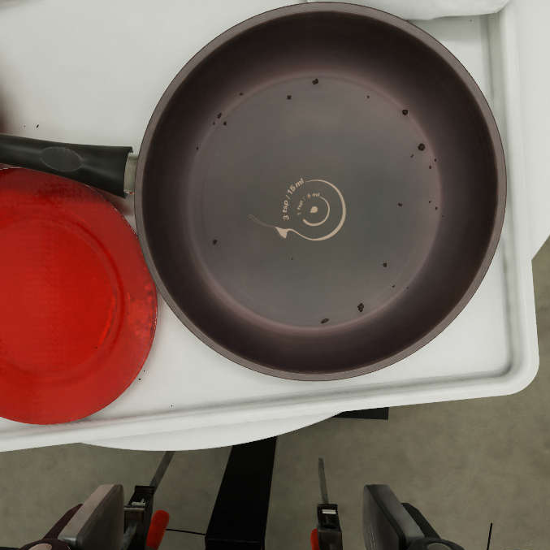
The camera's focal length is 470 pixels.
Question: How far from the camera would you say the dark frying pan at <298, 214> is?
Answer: Around 0.449 metres.

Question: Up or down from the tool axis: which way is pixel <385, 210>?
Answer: Up.

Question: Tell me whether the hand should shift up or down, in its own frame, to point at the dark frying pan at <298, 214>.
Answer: Up.

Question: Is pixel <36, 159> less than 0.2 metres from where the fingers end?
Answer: Nope.

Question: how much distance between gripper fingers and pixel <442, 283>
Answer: Around 0.332 metres.

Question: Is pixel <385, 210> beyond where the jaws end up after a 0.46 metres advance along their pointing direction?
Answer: Nope.

